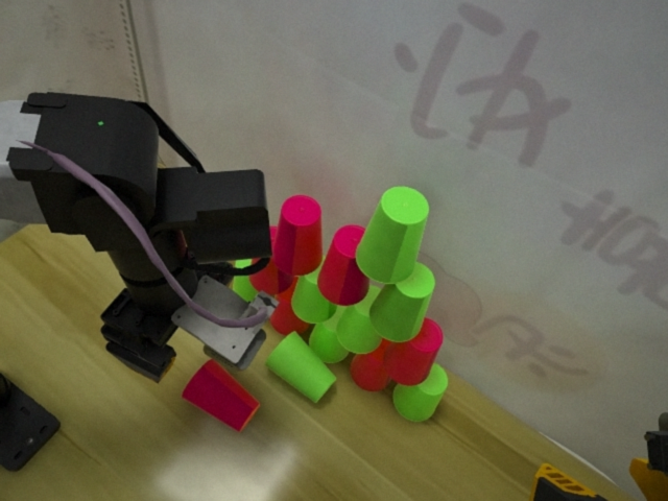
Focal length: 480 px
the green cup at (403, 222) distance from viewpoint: 40.0 centimetres.
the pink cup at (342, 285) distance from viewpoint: 51.2 centimetres.
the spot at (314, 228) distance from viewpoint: 50.3 centimetres.
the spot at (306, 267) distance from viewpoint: 54.7 centimetres.
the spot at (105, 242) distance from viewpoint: 31.2 centimetres.
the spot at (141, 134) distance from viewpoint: 30.6 centimetres.
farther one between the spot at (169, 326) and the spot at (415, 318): The spot at (415, 318).
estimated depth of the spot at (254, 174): 35.5 centimetres.
